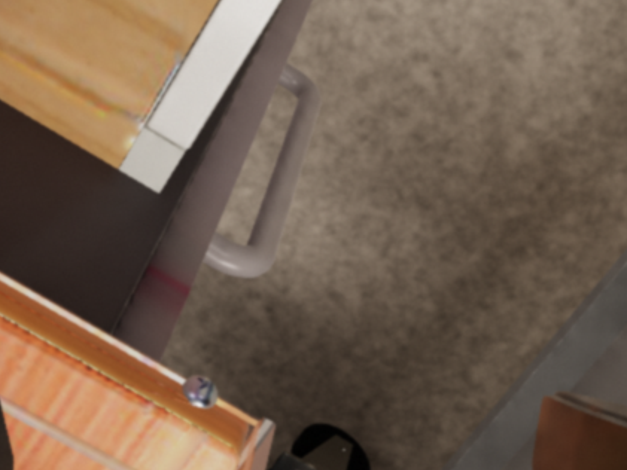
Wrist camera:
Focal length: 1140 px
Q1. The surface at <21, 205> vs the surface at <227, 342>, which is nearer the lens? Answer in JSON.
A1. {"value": "surface at <21, 205>"}

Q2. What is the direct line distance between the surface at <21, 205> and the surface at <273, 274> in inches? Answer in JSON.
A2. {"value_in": 22.1}

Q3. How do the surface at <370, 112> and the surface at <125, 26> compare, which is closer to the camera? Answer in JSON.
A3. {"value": "surface at <125, 26>"}

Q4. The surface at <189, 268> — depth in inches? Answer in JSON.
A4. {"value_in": 11.2}

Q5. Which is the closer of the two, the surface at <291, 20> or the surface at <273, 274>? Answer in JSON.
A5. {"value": "surface at <291, 20>"}

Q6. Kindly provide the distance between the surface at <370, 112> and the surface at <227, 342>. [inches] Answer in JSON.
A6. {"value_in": 8.3}

